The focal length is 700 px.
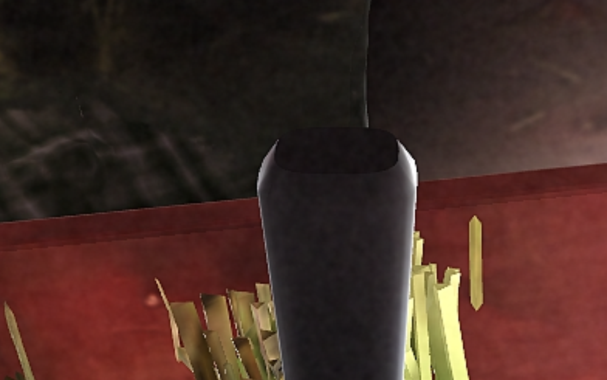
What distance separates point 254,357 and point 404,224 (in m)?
0.153

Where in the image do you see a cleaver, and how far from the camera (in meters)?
[322,306], 0.128 meters

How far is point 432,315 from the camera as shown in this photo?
25.8 cm

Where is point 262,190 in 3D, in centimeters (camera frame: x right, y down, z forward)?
(-0.7, 0.0, 11.8)

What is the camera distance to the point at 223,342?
280 millimetres

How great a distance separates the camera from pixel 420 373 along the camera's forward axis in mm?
259

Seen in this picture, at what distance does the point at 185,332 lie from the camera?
0.895 feet

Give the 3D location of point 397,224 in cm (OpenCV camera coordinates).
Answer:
(1.6, 0.6, 11.7)

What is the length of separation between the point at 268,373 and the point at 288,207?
6.49 inches

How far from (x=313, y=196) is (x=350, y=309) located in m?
0.026

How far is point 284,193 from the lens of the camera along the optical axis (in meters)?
0.115

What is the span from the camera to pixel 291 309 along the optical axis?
130 mm

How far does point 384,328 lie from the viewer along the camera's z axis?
5.16 inches

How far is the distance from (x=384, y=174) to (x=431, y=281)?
0.472ft

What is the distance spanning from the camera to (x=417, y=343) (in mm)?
255
